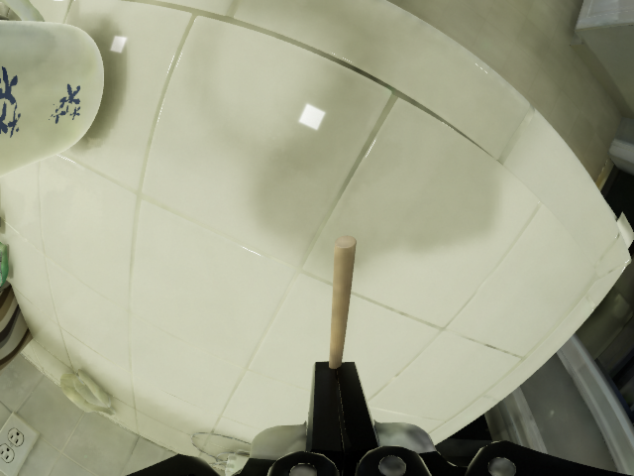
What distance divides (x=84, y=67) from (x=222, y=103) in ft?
0.259

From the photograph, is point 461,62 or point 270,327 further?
point 270,327

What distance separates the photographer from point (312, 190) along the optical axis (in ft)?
0.480

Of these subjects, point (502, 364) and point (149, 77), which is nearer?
point (149, 77)

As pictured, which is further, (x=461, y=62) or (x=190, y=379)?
(x=190, y=379)

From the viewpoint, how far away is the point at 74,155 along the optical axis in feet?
0.467

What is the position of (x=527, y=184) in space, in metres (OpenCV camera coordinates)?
(0.122, -0.031, 0.134)

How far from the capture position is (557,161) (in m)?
0.123

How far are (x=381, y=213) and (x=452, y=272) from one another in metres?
0.061

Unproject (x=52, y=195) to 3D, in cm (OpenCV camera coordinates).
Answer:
(-20.8, -3.3, 15.7)

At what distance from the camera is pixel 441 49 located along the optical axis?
0.107 meters

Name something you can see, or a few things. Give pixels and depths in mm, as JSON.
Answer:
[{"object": "wooden stick", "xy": [341, 271], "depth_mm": 52}]

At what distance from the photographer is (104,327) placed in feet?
0.709

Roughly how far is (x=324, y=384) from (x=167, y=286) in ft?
0.519

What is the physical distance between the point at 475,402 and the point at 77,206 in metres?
0.394

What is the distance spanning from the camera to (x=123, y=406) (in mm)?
298

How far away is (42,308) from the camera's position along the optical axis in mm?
224

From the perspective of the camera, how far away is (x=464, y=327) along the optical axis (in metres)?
0.182
